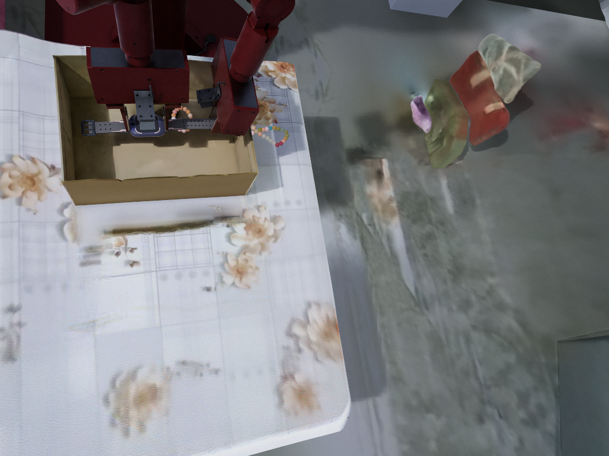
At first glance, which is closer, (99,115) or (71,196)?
(71,196)

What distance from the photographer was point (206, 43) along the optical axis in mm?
1161

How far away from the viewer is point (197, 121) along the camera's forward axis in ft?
2.473

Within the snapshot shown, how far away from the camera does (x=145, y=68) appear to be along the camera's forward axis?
586 millimetres

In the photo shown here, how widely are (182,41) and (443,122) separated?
101.8 cm

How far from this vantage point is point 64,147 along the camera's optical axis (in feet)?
2.111

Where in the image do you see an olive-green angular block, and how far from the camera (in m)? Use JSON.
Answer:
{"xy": [451, 110], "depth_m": 1.526}

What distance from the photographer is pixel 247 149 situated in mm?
753

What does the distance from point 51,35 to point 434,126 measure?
4.369 feet

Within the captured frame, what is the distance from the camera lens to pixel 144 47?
55.3 centimetres

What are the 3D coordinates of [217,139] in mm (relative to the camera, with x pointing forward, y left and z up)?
(837, 184, 188)

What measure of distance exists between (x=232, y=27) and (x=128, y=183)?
78.9cm

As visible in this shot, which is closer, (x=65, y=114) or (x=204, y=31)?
(x=65, y=114)

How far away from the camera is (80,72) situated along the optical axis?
701mm

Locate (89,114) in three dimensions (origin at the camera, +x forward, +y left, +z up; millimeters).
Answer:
(760, 415, 220)

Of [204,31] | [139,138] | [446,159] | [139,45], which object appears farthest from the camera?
[446,159]

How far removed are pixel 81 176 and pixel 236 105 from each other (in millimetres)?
336

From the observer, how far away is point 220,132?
0.769 metres
